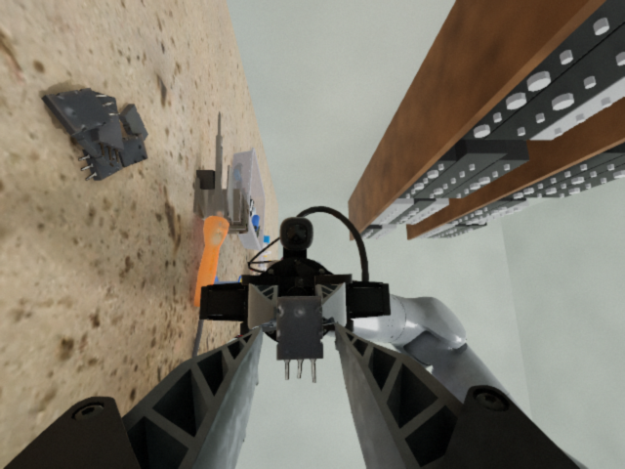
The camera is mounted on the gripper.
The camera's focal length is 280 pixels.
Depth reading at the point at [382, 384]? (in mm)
85 mm
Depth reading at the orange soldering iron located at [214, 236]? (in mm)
342 mm
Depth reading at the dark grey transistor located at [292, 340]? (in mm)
116 mm
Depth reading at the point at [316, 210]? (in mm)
309 mm
